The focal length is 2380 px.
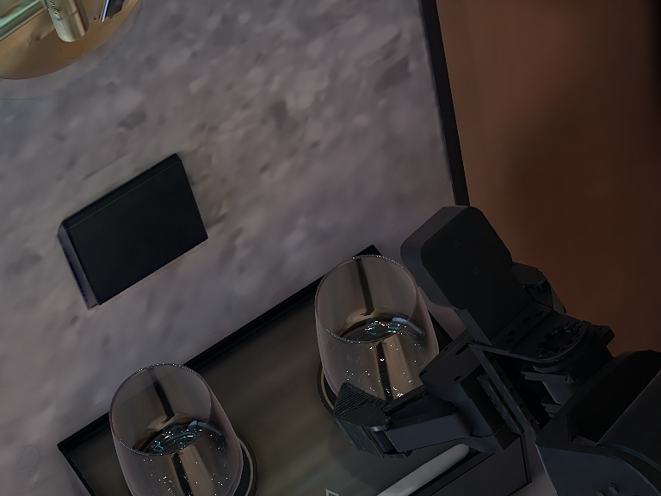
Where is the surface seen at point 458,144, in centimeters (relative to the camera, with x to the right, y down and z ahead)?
(8.9, -7.2, 165.6)

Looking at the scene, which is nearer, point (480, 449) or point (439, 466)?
point (480, 449)

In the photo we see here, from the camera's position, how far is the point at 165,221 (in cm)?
151.4

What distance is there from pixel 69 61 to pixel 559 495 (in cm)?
36.0

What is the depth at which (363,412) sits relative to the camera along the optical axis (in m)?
1.477

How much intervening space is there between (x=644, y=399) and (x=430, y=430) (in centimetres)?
20.9

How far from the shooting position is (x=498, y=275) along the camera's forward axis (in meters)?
1.366

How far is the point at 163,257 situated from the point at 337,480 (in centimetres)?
19.6

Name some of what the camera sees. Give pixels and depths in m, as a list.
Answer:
- white toothbrush [448, 460]: 1.587 m
- transparent glass [172, 424]: 1.621 m

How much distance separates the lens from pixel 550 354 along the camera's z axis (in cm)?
132.6

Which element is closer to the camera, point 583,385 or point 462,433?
point 583,385

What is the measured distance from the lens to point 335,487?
1595 mm

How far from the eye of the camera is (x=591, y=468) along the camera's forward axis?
4.100 ft

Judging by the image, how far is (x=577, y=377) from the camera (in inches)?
52.00

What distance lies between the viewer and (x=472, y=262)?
1.359m

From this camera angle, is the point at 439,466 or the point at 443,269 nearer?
the point at 443,269

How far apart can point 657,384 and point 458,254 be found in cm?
15.1

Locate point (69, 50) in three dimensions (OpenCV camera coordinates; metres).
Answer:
(-0.145, -0.109, 1.318)
